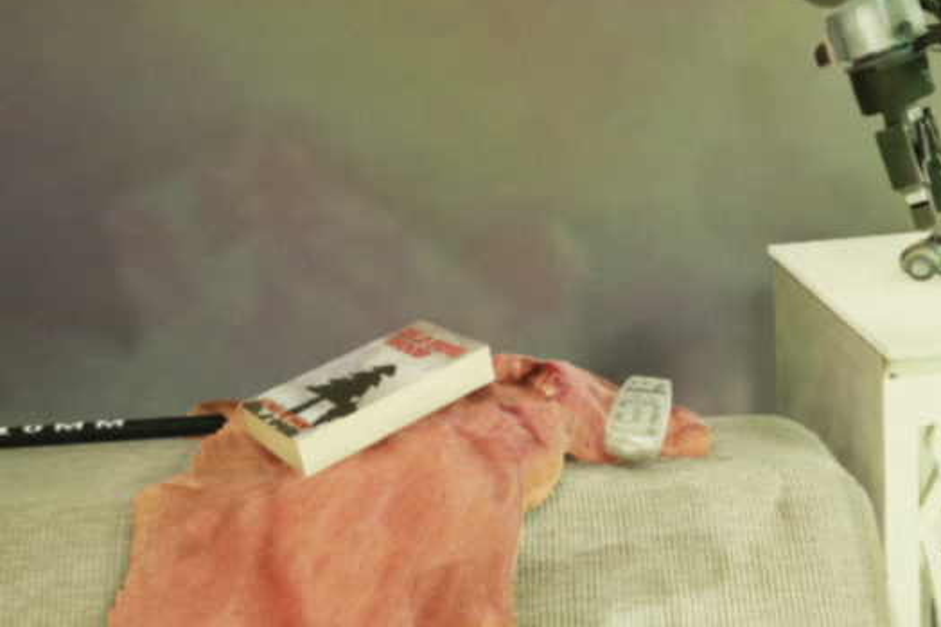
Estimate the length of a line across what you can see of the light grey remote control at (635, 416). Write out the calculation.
Actual span ~ 4.8 cm
Edge pixels: (609, 411), (667, 423)
Span in the image = sqrt((667 - 609)**2 + (423 - 411)**2) = 59 px
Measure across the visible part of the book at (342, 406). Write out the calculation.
Actual span ~ 18.1 cm
Edge pixels: (264, 445), (475, 340)
Span in the image = sqrt((475 - 264)**2 + (445 - 340)**2) = 236 px
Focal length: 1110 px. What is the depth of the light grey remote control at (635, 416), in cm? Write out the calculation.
Depth = focal length * actual span / span in the image = 1110 * 4.8 / 59 = 90.3 cm
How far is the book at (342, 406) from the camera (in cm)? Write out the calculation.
Depth = focal length * actual span / span in the image = 1110 * 18.1 / 236 = 85.1 cm
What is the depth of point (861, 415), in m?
0.99
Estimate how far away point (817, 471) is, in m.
0.84
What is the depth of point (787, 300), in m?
1.24
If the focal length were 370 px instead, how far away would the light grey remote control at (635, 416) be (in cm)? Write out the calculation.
Depth = focal length * actual span / span in the image = 370 * 4.8 / 59 = 30.1 cm
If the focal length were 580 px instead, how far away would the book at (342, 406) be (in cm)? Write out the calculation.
Depth = focal length * actual span / span in the image = 580 * 18.1 / 236 = 44.5 cm
